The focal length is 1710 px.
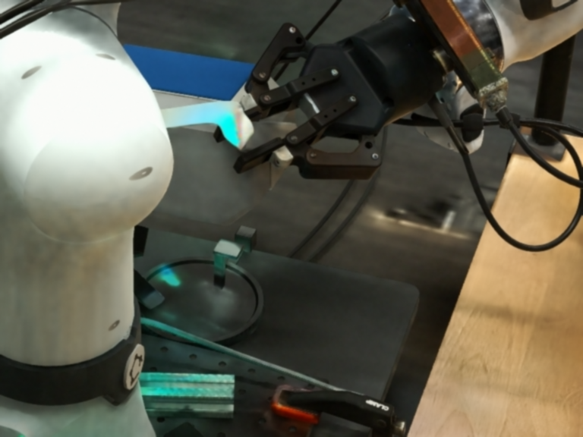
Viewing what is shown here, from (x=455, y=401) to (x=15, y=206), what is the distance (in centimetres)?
52.9

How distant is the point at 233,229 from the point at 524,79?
70.6 centimetres

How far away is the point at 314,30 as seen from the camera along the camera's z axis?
63.38 inches

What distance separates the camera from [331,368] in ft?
4.674

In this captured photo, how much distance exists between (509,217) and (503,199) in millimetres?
27

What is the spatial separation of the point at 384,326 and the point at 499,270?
0.145 meters

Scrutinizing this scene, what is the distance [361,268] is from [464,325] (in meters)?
1.209

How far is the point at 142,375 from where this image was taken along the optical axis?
1356mm

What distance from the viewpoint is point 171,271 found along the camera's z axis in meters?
1.503

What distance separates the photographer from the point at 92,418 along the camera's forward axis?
1.193m

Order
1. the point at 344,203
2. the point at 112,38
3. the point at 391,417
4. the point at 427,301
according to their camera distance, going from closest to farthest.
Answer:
the point at 112,38, the point at 391,417, the point at 427,301, the point at 344,203

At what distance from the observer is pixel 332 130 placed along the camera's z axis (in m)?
1.296

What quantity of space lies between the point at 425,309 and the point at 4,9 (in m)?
1.652

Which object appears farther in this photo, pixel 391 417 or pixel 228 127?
pixel 391 417

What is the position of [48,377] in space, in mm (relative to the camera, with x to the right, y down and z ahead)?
(-164, 107, 1155)

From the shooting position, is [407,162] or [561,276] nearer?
[561,276]

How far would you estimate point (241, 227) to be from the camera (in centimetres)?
153.9

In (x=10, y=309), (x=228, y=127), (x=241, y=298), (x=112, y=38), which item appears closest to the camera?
(x=112, y=38)

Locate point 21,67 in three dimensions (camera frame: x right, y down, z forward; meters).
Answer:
(-0.158, -0.089, 1.002)

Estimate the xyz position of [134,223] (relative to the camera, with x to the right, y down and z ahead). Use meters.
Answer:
(-0.093, 0.003, 1.018)

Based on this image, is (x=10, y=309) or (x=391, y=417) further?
(x=391, y=417)

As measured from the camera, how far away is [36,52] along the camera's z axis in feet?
3.305

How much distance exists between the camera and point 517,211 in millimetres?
1623
